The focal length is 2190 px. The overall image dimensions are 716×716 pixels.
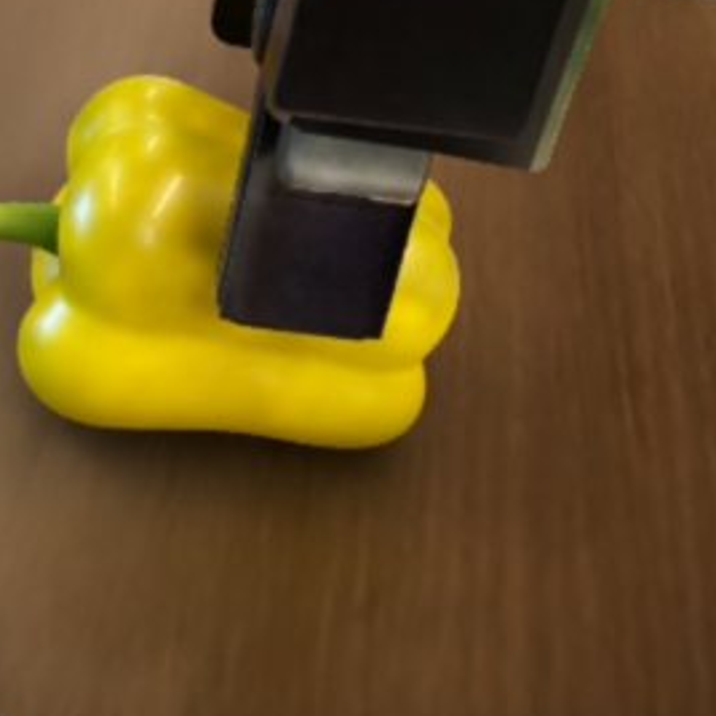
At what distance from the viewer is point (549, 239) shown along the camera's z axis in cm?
38.2

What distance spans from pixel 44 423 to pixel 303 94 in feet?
0.34

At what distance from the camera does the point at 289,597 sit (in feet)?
0.97

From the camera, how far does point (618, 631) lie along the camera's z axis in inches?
11.99

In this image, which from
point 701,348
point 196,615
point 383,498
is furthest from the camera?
point 701,348

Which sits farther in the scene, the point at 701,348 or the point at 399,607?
the point at 701,348

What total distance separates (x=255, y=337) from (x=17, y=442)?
0.04 meters

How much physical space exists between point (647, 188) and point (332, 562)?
129 mm

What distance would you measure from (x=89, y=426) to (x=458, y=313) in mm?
71

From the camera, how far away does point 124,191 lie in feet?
0.94

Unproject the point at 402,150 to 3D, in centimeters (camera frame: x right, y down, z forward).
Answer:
(0.5, -2.3, 24.5)

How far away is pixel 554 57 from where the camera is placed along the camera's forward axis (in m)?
0.22

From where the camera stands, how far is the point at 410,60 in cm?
22.1

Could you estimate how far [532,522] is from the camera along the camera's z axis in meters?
0.32

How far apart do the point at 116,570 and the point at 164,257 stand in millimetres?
42

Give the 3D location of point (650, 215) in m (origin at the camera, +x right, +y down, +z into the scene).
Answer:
(0.053, -0.026, 0.395)

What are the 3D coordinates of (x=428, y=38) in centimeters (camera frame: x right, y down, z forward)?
(0.7, -3.2, 22.0)

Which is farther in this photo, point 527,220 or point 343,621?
point 527,220

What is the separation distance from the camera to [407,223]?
0.27 metres

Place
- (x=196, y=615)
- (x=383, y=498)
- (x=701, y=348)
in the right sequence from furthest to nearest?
1. (x=701, y=348)
2. (x=383, y=498)
3. (x=196, y=615)

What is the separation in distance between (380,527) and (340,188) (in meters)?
0.08

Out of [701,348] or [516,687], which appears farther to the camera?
[701,348]

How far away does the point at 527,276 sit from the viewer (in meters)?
0.37
